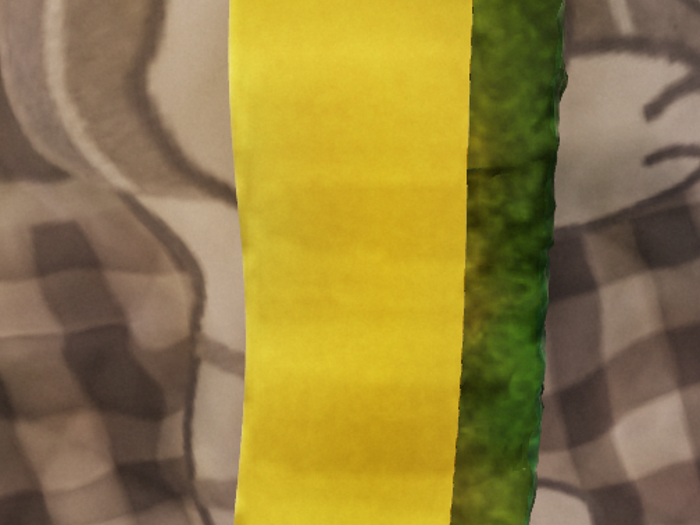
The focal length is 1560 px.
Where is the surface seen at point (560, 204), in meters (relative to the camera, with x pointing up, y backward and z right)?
(0.008, -0.216, 0.029)

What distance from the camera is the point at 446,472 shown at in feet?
0.505

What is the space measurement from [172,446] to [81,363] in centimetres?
1.8

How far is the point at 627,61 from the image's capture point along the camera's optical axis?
210mm

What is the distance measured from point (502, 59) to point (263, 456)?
4.7 centimetres

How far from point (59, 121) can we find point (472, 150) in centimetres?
9.7

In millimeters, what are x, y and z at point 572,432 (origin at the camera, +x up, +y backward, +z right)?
(-24, -223, 32)

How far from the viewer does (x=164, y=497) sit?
0.769ft

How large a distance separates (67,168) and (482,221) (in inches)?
3.75

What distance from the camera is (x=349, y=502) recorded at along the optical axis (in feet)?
0.506

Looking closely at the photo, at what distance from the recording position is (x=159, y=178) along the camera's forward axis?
22.2 cm

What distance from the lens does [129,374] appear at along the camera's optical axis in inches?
9.00

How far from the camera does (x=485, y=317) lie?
0.494 ft

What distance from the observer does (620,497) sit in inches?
8.82

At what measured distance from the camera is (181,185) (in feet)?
0.728

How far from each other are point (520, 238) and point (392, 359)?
0.062 feet

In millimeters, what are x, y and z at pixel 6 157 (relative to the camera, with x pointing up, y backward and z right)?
(15, -224, -49)
